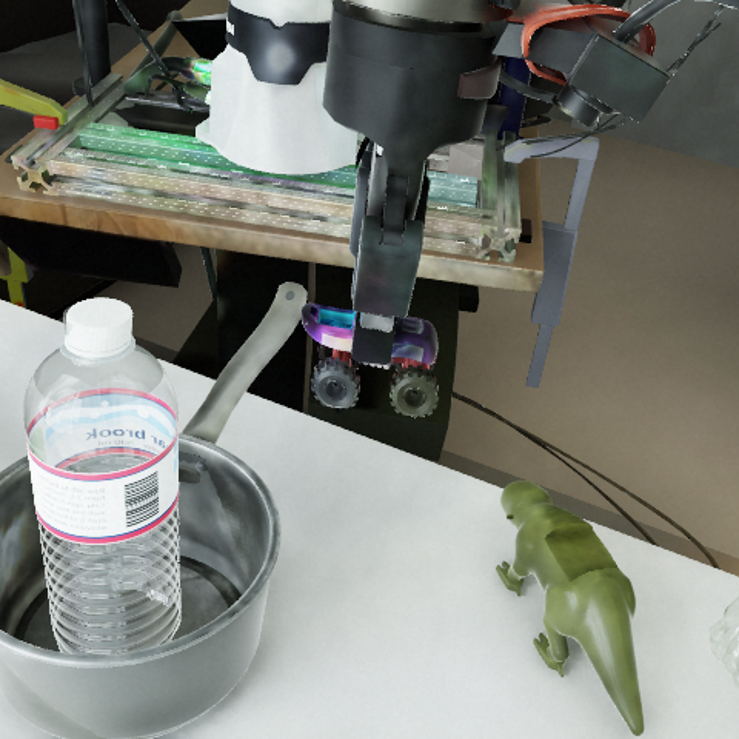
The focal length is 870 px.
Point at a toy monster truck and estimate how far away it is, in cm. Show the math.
Location: (328, 331)
Edge pixels: (329, 306), (344, 407)
Size in the image = sqrt((344 - 329)^2 + (407 - 306)^2) = 102 px
Actual size: about 5.7 cm
Depth = focal length * actual size / size in the image = 870 * 5.7 / 102 = 48.6 cm
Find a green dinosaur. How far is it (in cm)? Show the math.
Location: (575, 575)
Edge pixels: (515, 482), (643, 732)
Size in the image = sqrt((643 - 515)^2 + (732 - 482)^2) = 281 px
Actual size: about 15.6 cm
Depth = focal length * actual size / size in the image = 870 * 15.6 / 281 = 48.3 cm
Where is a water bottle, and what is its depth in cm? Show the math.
Location: (90, 553)
Edge pixels: (32, 479), (178, 478)
Size in the image = sqrt((178 - 32)^2 + (479 - 478)^2) = 146 px
Actual size: about 6.1 cm
Depth = focal length * actual size / size in the image = 870 * 6.1 / 146 = 36.3 cm
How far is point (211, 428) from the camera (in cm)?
49.5
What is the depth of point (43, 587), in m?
0.483
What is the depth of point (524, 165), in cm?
107.3
